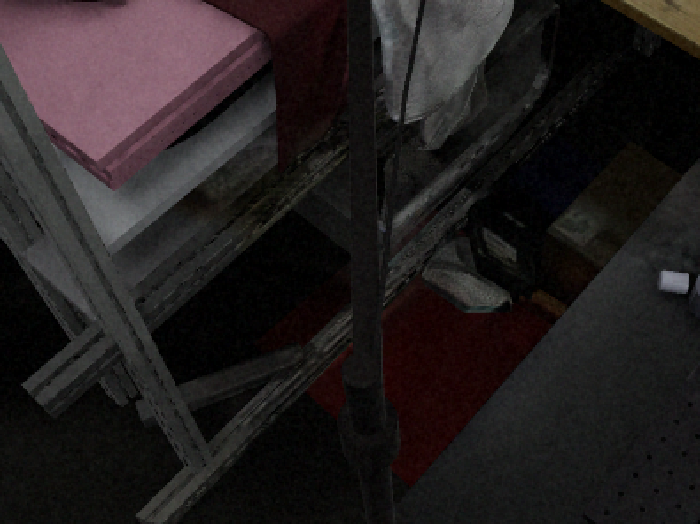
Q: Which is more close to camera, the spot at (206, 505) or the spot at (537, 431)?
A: spot at (537, 431)
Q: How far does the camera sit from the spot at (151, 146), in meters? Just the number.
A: 1.127
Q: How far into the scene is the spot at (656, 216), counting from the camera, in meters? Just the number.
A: 1.179
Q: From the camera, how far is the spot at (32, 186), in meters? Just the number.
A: 1.032
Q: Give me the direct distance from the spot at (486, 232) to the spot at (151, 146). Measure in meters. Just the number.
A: 0.900
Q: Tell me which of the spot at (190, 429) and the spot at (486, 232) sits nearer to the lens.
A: spot at (190, 429)
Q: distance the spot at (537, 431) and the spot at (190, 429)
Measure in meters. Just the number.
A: 0.728
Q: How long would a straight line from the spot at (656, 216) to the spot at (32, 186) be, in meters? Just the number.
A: 0.682
